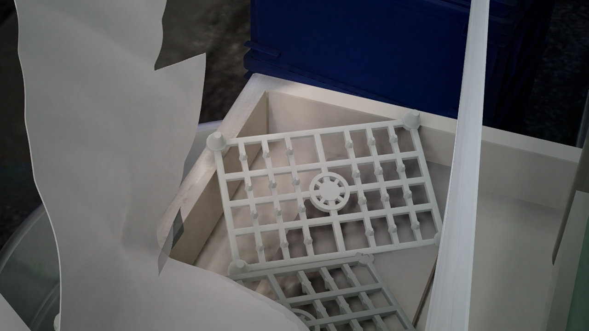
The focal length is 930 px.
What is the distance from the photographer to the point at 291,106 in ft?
1.447

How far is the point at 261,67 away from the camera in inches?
77.80

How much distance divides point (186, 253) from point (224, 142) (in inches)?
1.99

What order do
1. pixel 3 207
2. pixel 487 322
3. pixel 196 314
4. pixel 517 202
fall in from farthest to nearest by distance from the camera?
pixel 3 207 > pixel 517 202 > pixel 487 322 > pixel 196 314

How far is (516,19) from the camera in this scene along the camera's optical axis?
1628 millimetres

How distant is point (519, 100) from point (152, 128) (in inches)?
72.25

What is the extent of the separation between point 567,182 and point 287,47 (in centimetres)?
155.2

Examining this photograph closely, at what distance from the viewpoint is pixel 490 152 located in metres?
0.416

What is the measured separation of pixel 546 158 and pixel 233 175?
0.449ft

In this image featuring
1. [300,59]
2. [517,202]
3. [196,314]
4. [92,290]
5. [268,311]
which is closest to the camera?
[92,290]

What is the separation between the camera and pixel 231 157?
413 mm

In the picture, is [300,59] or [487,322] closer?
[487,322]

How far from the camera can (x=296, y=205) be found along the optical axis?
42.5 centimetres

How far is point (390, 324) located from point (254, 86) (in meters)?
0.139

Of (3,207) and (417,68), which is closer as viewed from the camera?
(417,68)

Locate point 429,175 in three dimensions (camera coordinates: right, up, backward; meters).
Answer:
(0.059, -0.005, -0.408)

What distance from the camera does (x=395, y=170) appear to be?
42.8 cm

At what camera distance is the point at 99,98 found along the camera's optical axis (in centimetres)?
26.1

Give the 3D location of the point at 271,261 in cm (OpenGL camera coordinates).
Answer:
(-1.0, -4.0, -38.2)

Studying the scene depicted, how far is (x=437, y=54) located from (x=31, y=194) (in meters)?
0.975

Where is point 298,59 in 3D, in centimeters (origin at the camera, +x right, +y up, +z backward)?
(0.9, 22.2, -194.3)

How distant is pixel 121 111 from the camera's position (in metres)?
0.273

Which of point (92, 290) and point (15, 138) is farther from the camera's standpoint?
point (15, 138)
